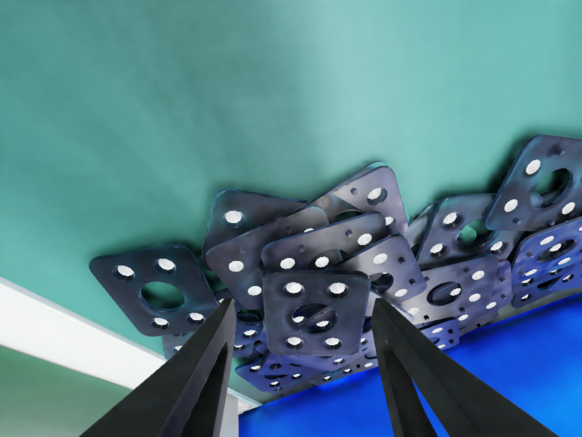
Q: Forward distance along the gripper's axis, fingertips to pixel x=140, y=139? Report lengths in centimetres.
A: 1.7 cm.
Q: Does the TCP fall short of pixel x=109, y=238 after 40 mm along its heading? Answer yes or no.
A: No.
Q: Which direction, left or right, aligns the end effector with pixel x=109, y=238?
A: Left.
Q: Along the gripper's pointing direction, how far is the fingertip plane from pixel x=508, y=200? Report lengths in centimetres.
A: 3.8 cm.
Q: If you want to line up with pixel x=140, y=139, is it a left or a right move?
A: Left.
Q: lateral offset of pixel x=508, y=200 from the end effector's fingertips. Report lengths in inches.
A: 3.7 in right.
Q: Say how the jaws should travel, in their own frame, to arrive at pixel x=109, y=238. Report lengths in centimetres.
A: 8.0 cm left; 2.1 cm up; 1.8 cm forward.
